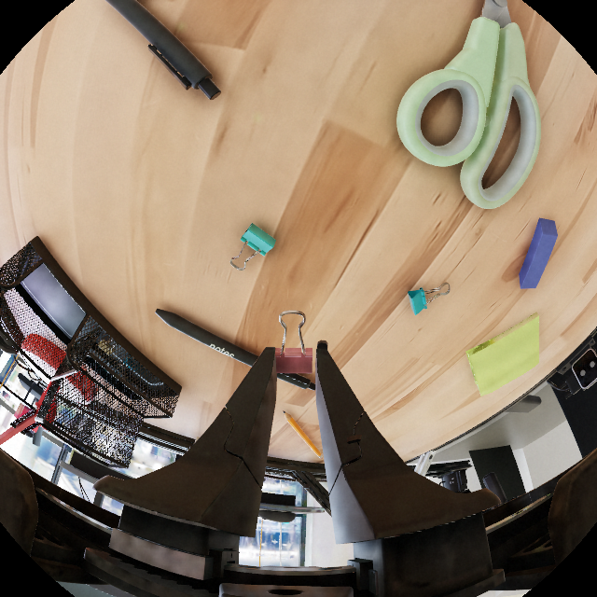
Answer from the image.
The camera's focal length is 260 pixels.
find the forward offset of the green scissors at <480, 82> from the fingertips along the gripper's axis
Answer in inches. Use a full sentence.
The forward distance from the fingertips along the gripper's pointing direction to the green scissors at <480, 82> is 1.3 in.

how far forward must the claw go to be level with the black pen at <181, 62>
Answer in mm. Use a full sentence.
The forward distance from the fingertips along the gripper's pointing direction to the black pen at <181, 62> is 38 mm.

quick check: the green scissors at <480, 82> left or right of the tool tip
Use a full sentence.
With the gripper as reference, the green scissors at <480, 82> sits to the right.

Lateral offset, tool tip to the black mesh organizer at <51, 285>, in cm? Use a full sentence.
Relative to the jaws, the side-to-side position of the black mesh organizer at <51, 285> is 21.7 cm to the left.

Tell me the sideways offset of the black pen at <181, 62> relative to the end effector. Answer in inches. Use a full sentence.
Seen from the wrist camera, the black pen at <181, 62> is offset from the fingertips by 1.8 in to the left.

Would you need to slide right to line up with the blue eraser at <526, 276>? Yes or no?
Yes.

